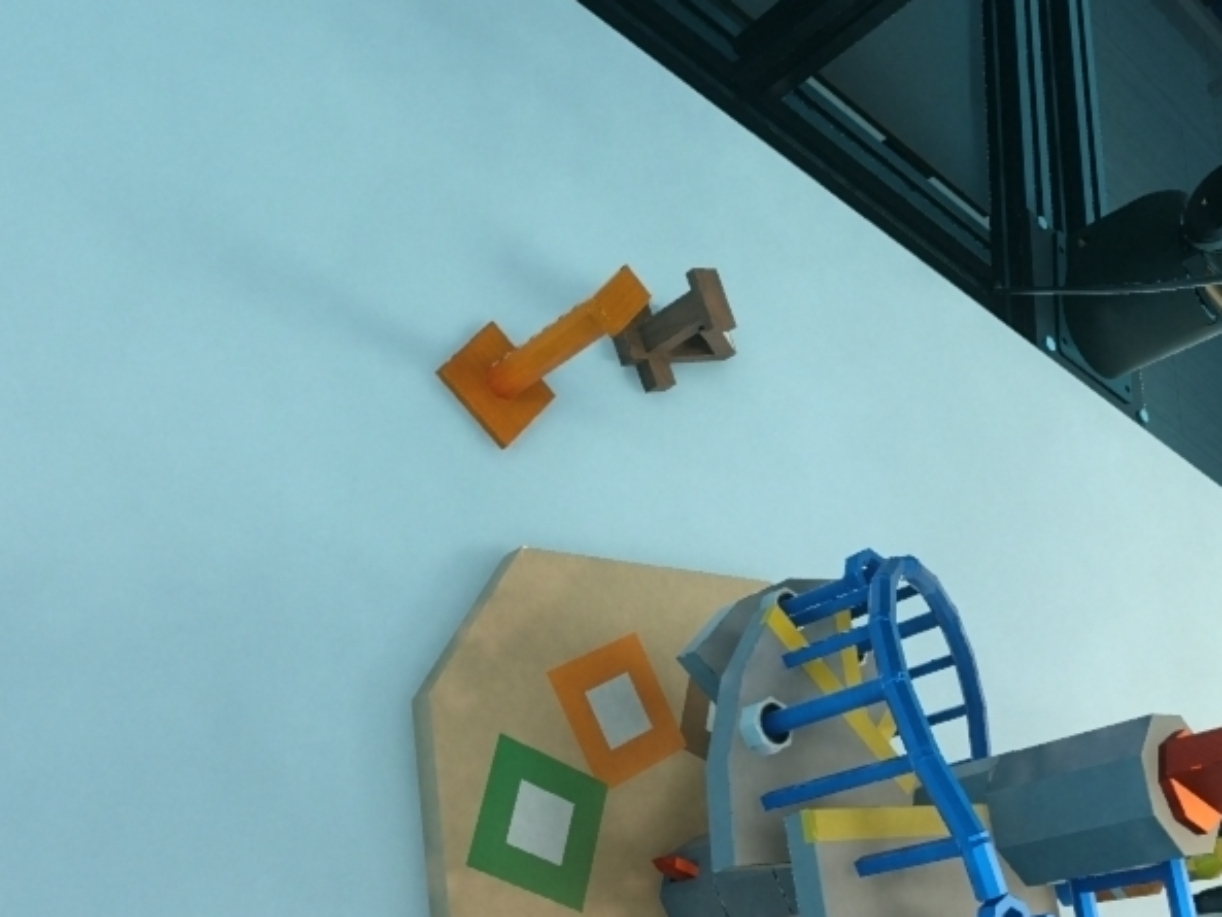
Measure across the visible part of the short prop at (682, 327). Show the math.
Real span: about 5.1 cm
Opposite edges: (618, 359), (729, 304)
Span in the image = sqrt((729 - 618)^2 + (359 - 304)^2) = 124 px
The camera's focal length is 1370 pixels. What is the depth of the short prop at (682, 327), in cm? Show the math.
Distance = focal length * real span / span in the image = 1370 * 5.1 / 124 = 56.3 cm
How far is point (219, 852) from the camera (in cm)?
38.3
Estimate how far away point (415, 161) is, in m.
0.508
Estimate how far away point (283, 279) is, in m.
0.452
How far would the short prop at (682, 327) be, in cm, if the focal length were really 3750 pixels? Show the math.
Distance = focal length * real span / span in the image = 3750 * 5.1 / 124 = 154.2 cm
